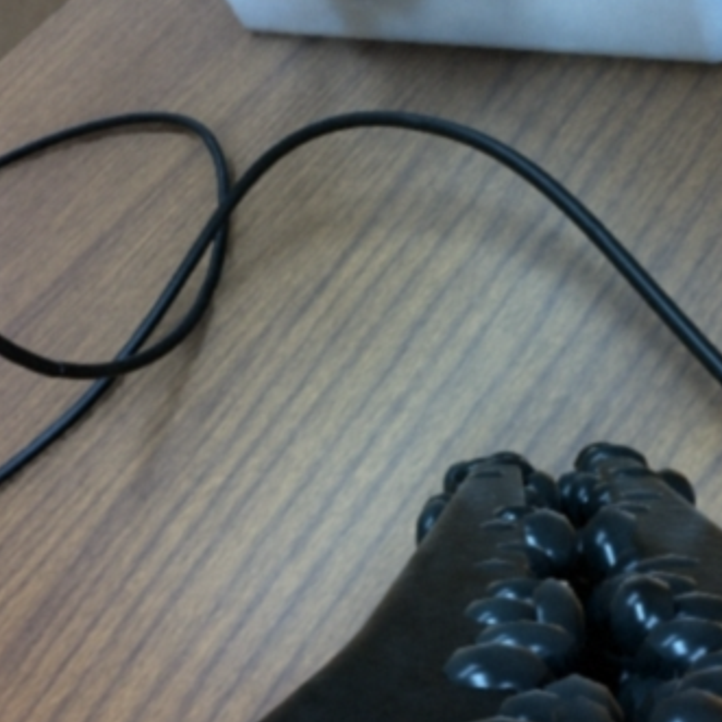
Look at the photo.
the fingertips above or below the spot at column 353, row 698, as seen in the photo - Above
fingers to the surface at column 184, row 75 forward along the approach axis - 33.3 cm
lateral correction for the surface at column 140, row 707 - Left
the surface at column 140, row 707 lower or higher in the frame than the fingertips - Lower
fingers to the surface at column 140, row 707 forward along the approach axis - 9.7 cm
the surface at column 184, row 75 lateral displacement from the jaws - 11.4 cm left
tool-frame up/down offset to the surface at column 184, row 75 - 5.7 cm down
